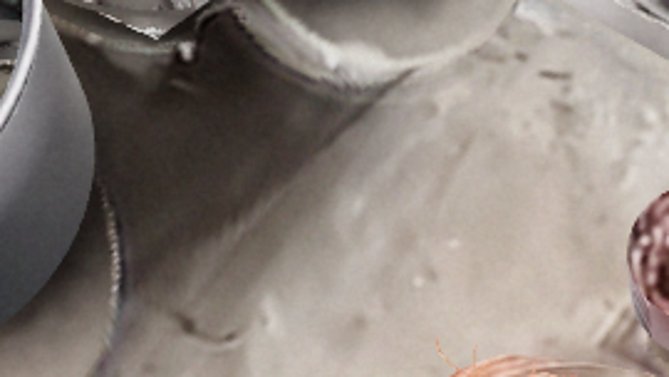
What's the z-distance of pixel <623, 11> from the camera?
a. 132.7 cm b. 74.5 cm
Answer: b.
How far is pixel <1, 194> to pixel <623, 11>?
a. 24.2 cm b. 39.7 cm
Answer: a.
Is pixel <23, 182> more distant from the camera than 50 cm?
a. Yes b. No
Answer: a.
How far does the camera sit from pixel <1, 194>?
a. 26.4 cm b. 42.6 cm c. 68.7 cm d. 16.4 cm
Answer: c.
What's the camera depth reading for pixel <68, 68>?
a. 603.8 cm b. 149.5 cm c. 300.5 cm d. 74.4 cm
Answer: d.
